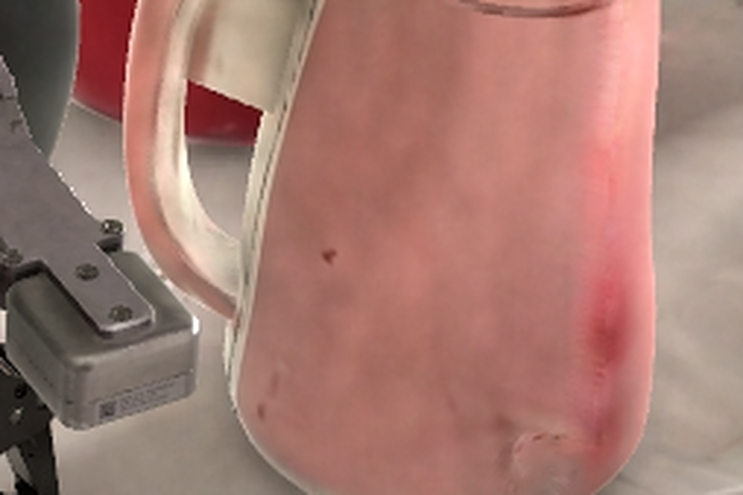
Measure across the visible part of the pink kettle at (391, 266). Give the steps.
Physical span ≈ 18.7 cm
Edges: (158, 266), (651, 266)
Span in the image = 651 - 158 = 493 px
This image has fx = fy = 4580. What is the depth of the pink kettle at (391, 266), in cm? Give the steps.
Depth = focal length · physical span / span in the image = 4580 · 18.7 / 493 = 173.7 cm
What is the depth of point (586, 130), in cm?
163.9
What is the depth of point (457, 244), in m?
1.653
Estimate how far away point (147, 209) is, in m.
1.720
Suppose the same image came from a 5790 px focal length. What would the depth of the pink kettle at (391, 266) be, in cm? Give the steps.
Depth = focal length · physical span / span in the image = 5790 · 18.7 / 493 = 219.6 cm
